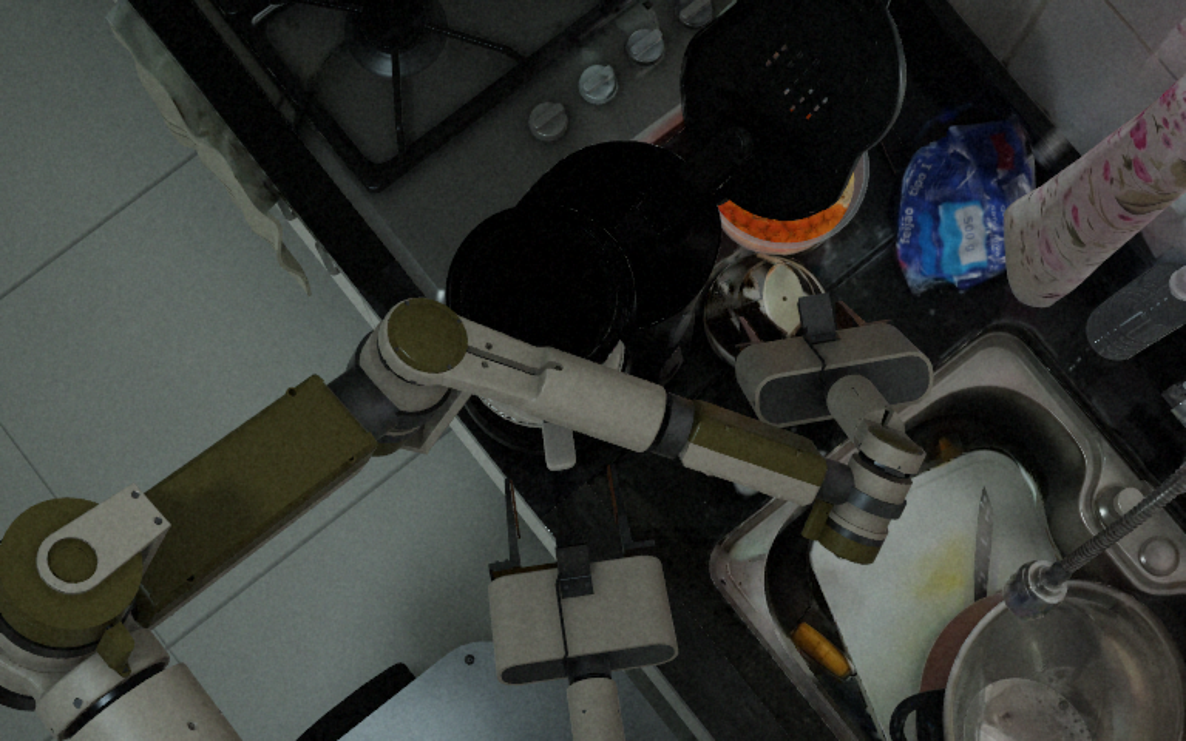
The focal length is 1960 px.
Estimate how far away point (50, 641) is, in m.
1.15
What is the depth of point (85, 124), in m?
2.90
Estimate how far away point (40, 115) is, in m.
2.91
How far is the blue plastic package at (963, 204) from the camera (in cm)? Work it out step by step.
True size ≈ 16.0 cm
Endpoints: (953, 125), (974, 285)
Apparent size = √((974 - 953)² + (285 - 125)²) = 161 px
Distance from the camera = focal length × true size / apparent size = 1960 × 16.0 / 161 = 194.8 cm
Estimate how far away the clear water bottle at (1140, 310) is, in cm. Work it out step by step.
True size ≈ 5.9 cm
Endpoints: (1124, 285), (1158, 340)
Apparent size = √((1158 - 1124)² + (340 - 285)²) = 65 px
Distance from the camera = focal length × true size / apparent size = 1960 × 5.9 / 65 = 177.9 cm
